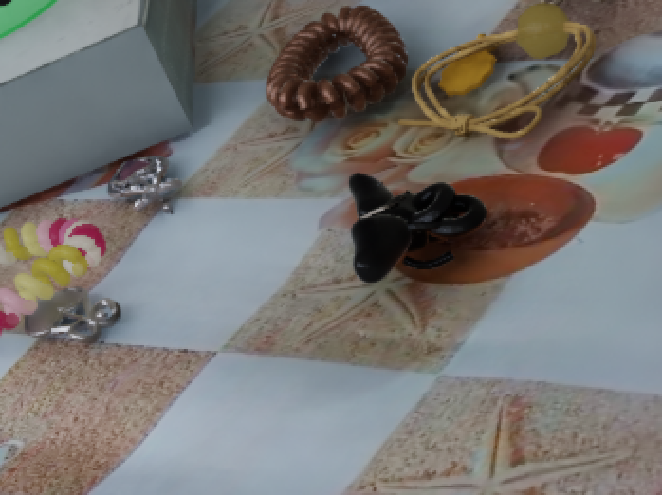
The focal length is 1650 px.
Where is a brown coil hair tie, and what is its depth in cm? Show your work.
Position in the image: (312, 99)
Endpoints: (265, 97), (399, 35)
Size in the image = sqrt((399 - 265)**2 + (97 - 35)**2) = 148 px
Actual size ~ 4.5 cm
Depth = focal length * actual size / size in the image = 1650 * 4.5 / 148 = 50.2 cm
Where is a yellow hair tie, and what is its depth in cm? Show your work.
Position in the image: (545, 40)
Endpoints: (421, 126), (595, 35)
Size in the image = sqrt((595 - 421)**2 + (126 - 35)**2) = 196 px
Actual size ~ 5.2 cm
Depth = focal length * actual size / size in the image = 1650 * 5.2 / 196 = 43.8 cm
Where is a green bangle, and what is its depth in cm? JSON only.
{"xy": [2, 19], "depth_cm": 65.7}
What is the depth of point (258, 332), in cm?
41.7
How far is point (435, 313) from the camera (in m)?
0.39
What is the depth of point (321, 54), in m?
0.51
